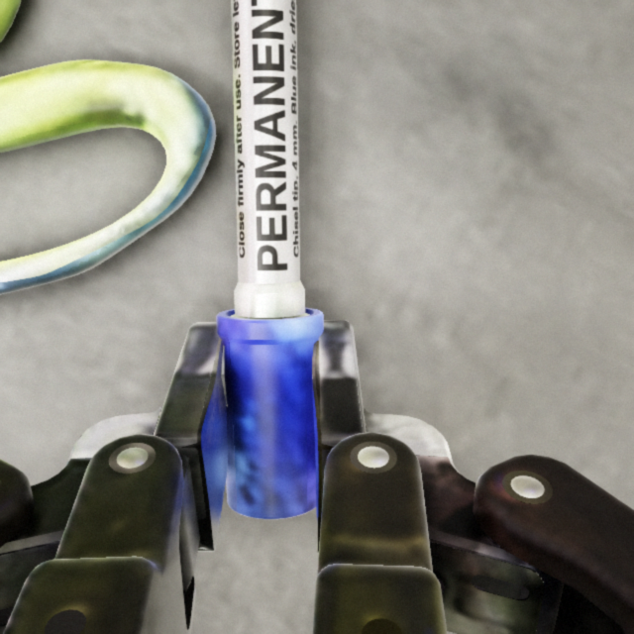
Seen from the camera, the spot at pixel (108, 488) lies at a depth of 8.7cm.
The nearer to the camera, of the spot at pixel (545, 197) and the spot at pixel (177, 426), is the spot at pixel (177, 426).
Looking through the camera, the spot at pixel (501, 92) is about 14.5cm away.
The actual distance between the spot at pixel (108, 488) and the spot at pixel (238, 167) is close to 5.9cm.
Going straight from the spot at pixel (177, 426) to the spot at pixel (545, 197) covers 9.0cm.
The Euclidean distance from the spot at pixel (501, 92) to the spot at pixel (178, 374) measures 8.5cm.
